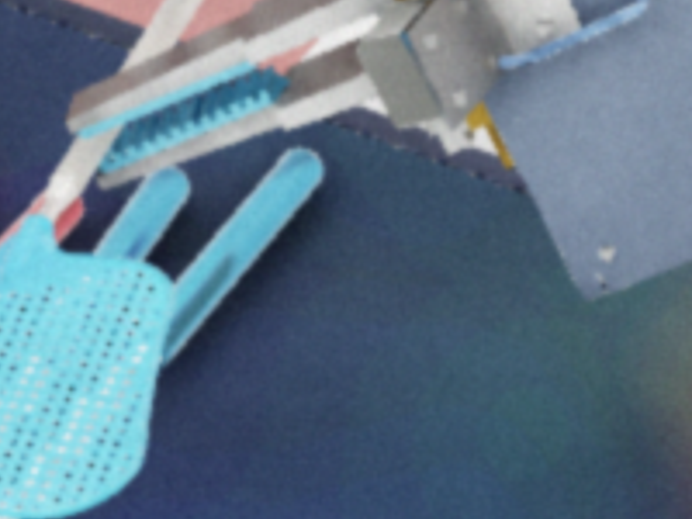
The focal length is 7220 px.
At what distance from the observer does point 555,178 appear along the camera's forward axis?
173.6 centimetres

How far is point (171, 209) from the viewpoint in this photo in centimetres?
193.3

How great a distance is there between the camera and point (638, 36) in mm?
1718

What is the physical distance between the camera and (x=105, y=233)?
1938mm

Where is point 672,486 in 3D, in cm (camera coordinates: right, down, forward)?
(8.4, 5.8, 185.9)

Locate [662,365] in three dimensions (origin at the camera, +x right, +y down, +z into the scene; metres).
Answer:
(0.083, 0.028, 1.897)

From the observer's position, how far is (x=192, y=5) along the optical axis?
5.976 ft

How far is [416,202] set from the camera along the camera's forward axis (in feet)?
6.40

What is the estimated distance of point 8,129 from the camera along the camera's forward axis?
1973 millimetres

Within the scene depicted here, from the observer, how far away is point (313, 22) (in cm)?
173.3

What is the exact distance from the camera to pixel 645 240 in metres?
1.74
